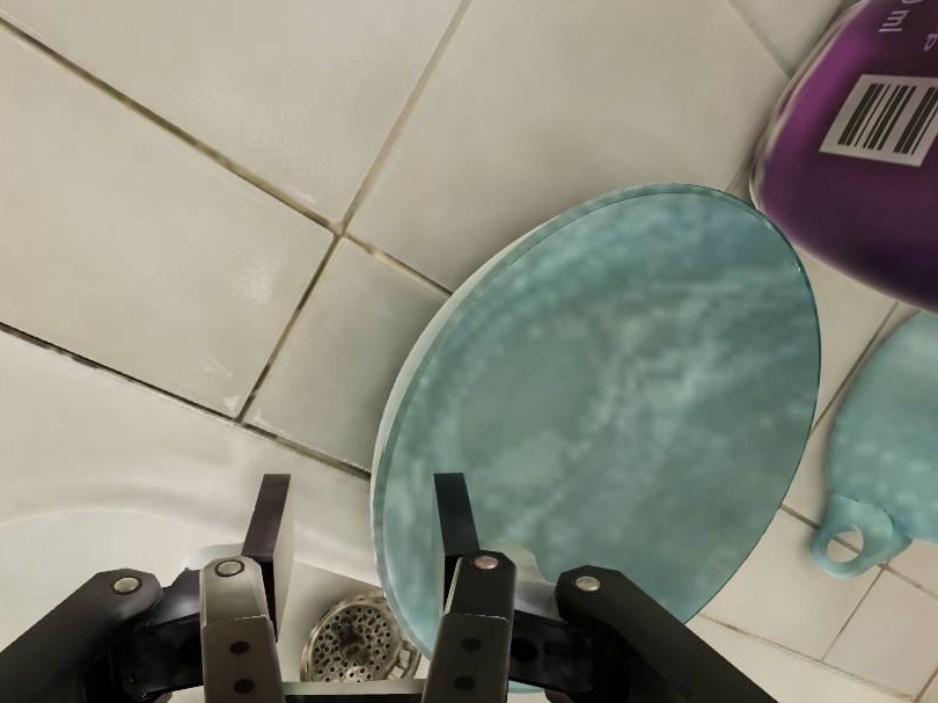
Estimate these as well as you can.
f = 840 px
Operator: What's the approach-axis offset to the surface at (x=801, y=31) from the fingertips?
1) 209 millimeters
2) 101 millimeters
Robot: 2
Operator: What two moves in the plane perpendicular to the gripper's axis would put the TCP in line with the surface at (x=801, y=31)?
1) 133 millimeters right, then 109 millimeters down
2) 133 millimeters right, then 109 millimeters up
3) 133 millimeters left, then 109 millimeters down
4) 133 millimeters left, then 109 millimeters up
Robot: 2
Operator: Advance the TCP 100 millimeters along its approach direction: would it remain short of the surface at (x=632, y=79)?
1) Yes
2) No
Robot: 2
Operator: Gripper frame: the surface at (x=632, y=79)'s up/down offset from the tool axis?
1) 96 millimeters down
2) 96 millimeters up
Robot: 2
